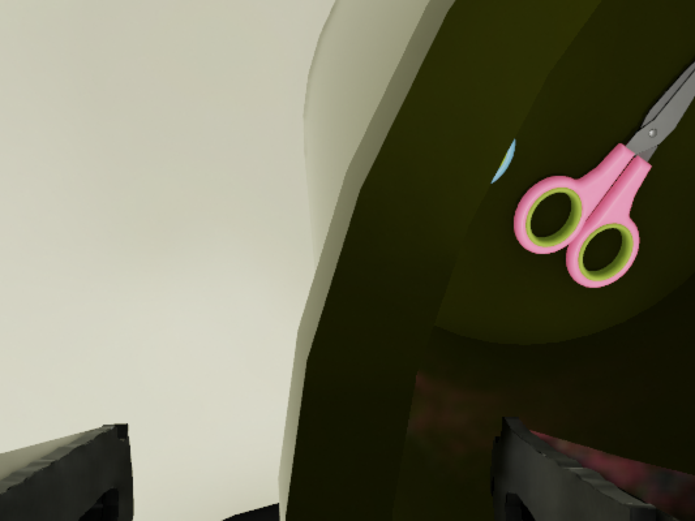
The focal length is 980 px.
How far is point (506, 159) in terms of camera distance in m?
0.422

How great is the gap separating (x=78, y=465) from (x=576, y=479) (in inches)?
2.46

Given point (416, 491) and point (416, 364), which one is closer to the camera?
point (416, 364)

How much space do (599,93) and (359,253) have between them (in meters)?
0.332

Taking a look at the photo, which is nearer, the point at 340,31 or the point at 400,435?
the point at 400,435

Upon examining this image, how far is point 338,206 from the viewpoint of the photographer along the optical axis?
12.9cm

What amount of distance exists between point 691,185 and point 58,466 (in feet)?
1.280

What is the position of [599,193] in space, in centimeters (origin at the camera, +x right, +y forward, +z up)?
(11.2, 43.5, 3.0)

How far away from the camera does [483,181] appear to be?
0.401 ft

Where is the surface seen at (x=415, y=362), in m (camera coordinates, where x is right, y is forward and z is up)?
(0.009, 0.129, -0.014)

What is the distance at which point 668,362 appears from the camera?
0.433m

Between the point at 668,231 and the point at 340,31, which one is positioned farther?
the point at 668,231

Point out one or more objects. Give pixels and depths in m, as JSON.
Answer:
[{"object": "scissors", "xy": [621, 196], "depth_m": 0.437}]

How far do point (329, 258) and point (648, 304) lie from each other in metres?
0.371

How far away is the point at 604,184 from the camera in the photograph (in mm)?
434

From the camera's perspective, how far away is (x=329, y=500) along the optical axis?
13.4cm

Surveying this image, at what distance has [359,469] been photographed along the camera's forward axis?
5.24 inches

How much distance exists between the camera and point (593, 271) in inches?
17.88
